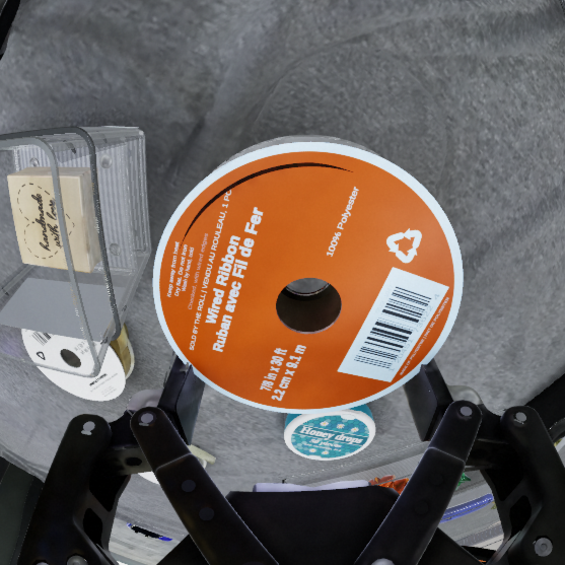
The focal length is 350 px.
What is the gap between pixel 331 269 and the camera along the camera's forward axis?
0.336 feet

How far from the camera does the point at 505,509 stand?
0.256 feet

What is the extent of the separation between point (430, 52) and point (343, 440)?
0.958 feet

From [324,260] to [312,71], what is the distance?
11.9 cm

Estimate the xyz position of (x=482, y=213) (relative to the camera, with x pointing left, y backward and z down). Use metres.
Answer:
(-0.127, -0.196, -0.043)

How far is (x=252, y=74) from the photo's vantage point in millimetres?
160

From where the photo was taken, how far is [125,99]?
0.548 ft

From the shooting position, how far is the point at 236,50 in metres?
0.153

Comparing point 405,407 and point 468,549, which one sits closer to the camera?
point 468,549

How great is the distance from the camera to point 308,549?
6.4 centimetres

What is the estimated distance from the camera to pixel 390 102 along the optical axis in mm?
167

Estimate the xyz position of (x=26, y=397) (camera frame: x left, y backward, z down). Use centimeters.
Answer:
(29.0, -31.3, 13.4)

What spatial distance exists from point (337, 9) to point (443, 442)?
0.634 ft

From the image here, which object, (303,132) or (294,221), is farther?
(303,132)

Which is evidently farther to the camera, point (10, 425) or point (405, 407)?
point (10, 425)

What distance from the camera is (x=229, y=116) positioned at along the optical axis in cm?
17.2
